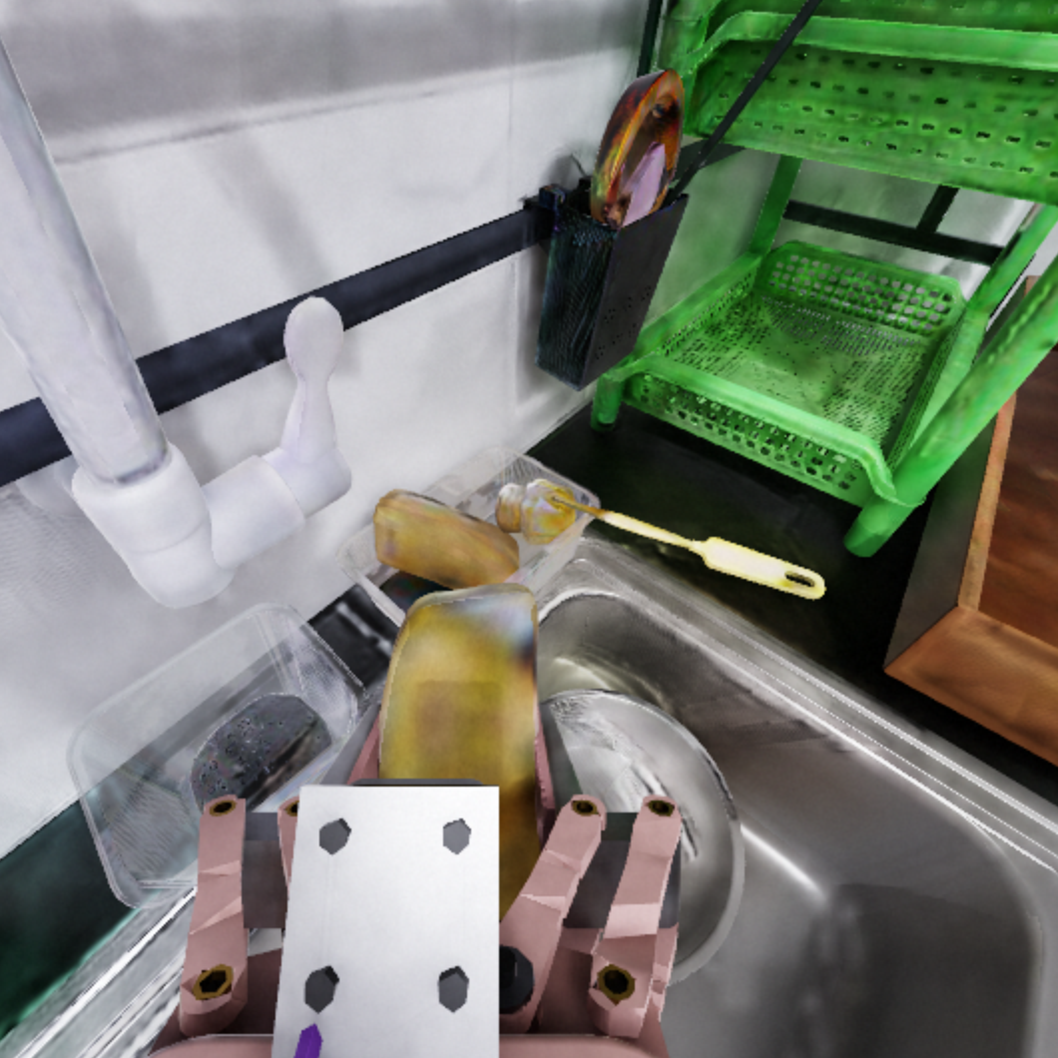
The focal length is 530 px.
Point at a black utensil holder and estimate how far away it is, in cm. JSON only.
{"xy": [609, 274], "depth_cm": 33.1}
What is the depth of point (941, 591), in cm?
29.8
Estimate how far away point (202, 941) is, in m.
0.093
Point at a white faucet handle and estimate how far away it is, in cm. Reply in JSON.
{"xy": [306, 346], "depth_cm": 18.9}
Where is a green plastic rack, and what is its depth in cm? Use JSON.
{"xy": [1037, 32], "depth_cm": 24.8}
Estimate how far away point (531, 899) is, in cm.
10.2
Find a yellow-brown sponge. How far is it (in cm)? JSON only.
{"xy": [436, 539], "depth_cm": 35.1}
